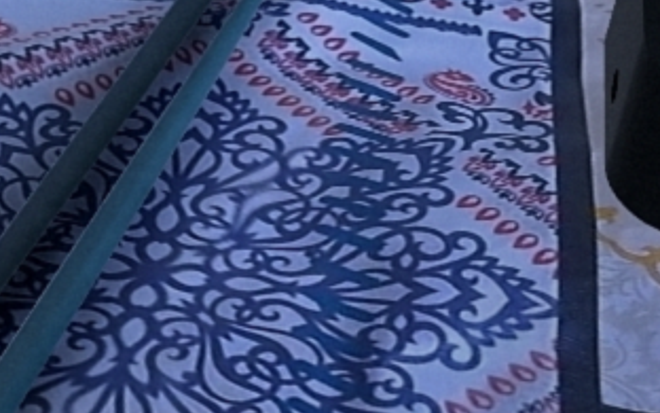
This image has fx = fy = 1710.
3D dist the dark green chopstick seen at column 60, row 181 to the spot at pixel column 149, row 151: 2.0 centimeters.
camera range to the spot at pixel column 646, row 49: 11.1 centimeters.
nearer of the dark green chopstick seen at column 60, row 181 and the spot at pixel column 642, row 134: The spot at pixel column 642, row 134.
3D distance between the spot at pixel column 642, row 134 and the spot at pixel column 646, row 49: 0.6 centimeters.
